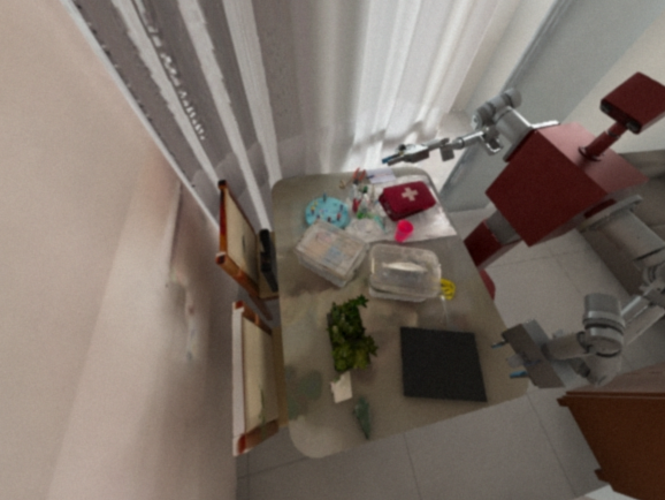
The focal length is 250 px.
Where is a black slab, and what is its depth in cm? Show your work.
Location: (436, 372)
Endpoints: (401, 361), (480, 366)
Size in the image = sqrt((480 - 401)^2 + (366 - 361)^2) = 79 px
Real size: about 26.8 cm
Depth = focal length * real size / size in the image = 250 * 26.8 / 79 = 84.8 cm
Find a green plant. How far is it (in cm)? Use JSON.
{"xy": [348, 315], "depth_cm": 83.1}
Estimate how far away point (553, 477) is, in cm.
132.0
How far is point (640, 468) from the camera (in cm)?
112.8
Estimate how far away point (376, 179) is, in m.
1.27
